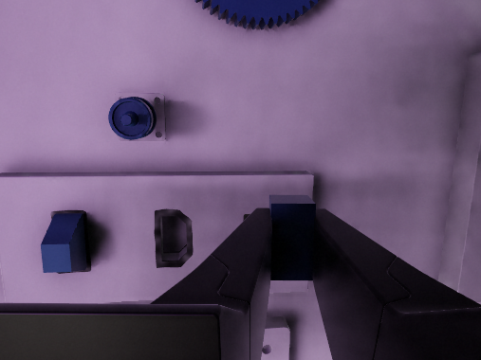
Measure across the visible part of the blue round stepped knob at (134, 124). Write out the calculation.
Real span ≈ 1.2 cm
Edge pixels: (127, 97), (138, 139)
Span in pixels = sqrt((138 - 127)^2 + (139 - 97)^2) = 43 px
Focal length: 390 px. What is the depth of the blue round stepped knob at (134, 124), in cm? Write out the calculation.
Depth = focal length * real span / span in pixels = 390 * 1.2 / 43 = 10.9 cm
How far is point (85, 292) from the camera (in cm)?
14.7
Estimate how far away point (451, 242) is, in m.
0.172
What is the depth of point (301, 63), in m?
0.149
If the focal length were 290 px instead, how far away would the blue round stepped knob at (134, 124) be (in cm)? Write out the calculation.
Depth = focal length * real span / span in pixels = 290 * 1.2 / 43 = 8.1 cm
